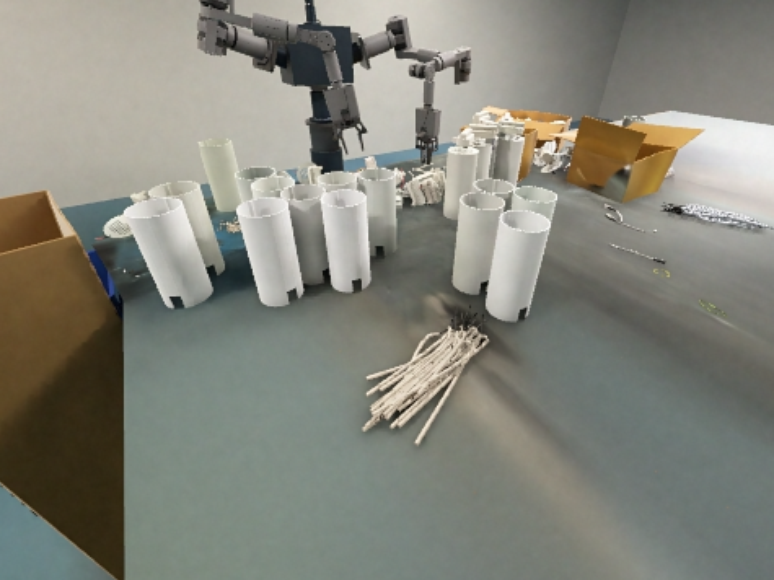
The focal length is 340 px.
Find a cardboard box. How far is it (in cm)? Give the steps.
Pixel: (641, 162)
Opposite edges: (619, 203), (627, 127)
Size in pixels = √((627 − 619)² + (203 − 127)²) = 76 px
Actual size ≈ 23.9 cm
Depth = focal length × actual size ÷ size in pixels = 340 × 23.9 ÷ 76 = 106.9 cm
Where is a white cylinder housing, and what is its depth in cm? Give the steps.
Pixel: (279, 276)
Opposite edges: (259, 198), (286, 304)
Size in pixels = √((286 − 259)² + (304 − 198)²) = 109 px
Actual size ≈ 20.6 cm
Depth = focal length × actual size ÷ size in pixels = 340 × 20.6 ÷ 109 = 64.3 cm
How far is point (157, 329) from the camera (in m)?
0.611
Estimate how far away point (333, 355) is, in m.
0.571
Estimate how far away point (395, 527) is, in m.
0.373
